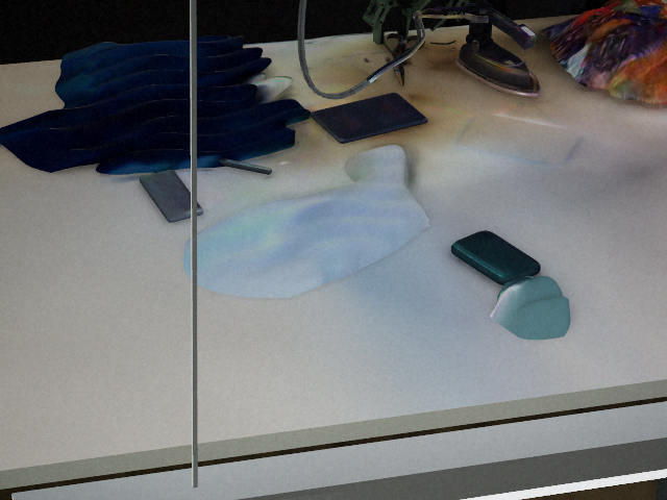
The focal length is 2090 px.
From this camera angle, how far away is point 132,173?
3.845 meters

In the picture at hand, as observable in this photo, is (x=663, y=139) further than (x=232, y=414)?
Yes

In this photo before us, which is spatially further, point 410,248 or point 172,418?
point 410,248

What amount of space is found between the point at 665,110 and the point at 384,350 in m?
1.032

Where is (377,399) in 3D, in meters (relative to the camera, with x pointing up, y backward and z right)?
(-0.235, -3.275, 0.069)

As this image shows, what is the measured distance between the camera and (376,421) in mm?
3234

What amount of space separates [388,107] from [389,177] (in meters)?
0.280

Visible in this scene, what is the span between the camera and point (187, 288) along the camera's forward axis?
3528 millimetres

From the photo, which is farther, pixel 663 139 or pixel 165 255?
pixel 663 139

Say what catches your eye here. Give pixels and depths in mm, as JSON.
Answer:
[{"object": "dark oblong case", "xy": [495, 266], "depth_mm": 3583}, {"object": "dark tablet", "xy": [389, 114], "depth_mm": 4061}, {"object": "black steam iron", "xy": [482, 57], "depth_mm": 4189}, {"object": "dark grey rod", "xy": [239, 166], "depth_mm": 3871}, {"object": "pale teal cloth", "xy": [523, 318], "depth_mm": 3462}, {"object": "long thin cable", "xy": [387, 68], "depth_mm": 3911}]

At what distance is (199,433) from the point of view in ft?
10.448

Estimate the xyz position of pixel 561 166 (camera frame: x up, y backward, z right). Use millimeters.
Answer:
(158, -3925, 428)

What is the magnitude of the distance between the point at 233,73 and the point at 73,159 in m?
0.451

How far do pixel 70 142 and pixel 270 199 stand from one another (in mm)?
407

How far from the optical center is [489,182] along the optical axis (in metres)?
3.863

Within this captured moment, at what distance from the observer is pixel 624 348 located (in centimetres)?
341.7

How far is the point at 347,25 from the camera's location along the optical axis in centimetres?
628.2

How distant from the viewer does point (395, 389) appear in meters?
3.300
